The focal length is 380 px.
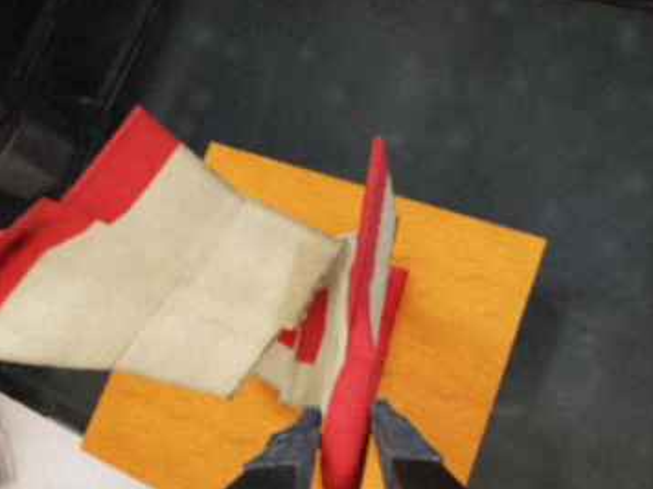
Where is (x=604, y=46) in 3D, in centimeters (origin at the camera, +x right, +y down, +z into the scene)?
(33.7, -23.6, 47.1)

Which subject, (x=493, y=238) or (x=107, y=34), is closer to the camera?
(x=493, y=238)

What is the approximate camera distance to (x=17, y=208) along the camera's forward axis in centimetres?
56.6

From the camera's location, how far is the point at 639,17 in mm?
471

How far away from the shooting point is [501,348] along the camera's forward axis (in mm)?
321

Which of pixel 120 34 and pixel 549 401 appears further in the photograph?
pixel 120 34

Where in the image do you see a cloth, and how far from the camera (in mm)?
(212, 293), 241 mm

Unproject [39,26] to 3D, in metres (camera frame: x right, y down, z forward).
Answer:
(-0.446, -0.335, 0.678)

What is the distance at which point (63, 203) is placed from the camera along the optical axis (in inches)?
6.47

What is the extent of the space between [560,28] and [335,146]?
31.2 cm

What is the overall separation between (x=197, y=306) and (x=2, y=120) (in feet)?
1.45

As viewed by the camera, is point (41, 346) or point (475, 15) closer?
point (41, 346)

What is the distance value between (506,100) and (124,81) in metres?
0.54

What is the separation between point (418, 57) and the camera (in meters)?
0.53

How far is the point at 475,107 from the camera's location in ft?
1.60

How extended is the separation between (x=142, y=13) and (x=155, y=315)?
1.893ft

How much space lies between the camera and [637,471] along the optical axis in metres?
0.34

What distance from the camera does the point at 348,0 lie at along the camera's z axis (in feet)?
1.89
